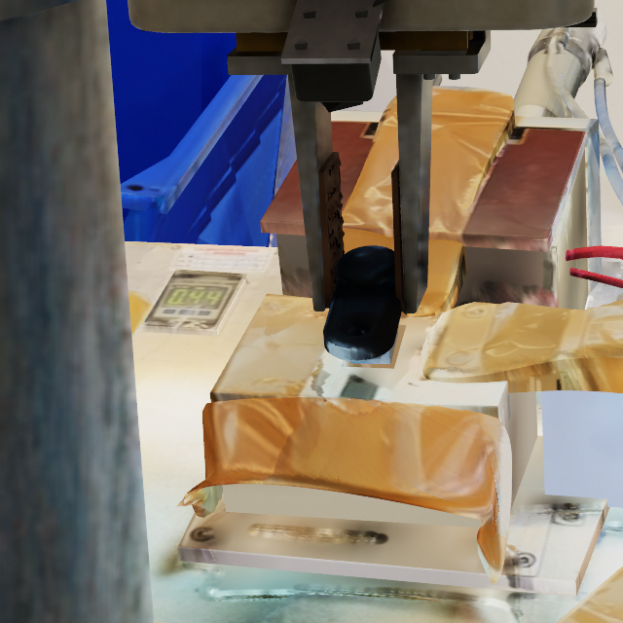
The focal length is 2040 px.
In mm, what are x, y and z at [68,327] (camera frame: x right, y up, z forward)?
(-33, -2, 279)

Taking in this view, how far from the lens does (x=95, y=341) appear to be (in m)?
0.288

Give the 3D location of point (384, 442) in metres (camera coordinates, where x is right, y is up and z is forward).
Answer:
(0.024, -0.042, 0.661)

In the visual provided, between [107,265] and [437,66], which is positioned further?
[437,66]

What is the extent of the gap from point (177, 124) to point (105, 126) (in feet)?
3.168

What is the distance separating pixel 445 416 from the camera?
2.154ft

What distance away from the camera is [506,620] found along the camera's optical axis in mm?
658

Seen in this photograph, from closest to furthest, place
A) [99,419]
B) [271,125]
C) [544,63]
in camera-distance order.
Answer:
[99,419]
[544,63]
[271,125]

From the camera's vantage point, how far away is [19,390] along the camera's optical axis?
0.889ft

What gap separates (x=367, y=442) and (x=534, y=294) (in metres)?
0.107

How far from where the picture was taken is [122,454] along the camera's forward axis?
301 millimetres

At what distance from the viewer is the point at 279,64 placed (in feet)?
2.127

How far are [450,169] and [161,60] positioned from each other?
1.662 ft

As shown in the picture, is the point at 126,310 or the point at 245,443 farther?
the point at 245,443

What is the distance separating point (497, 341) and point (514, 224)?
6.4cm

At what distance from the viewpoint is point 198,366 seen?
808 mm

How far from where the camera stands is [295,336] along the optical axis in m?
0.703

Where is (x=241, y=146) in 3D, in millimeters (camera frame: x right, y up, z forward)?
(-39, 93, 1144)

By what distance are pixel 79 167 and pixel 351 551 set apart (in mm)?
419

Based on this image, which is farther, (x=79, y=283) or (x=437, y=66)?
(x=437, y=66)

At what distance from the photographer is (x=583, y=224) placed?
797 millimetres

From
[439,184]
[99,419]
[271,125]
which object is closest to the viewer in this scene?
[99,419]

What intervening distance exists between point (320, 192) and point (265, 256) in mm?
216
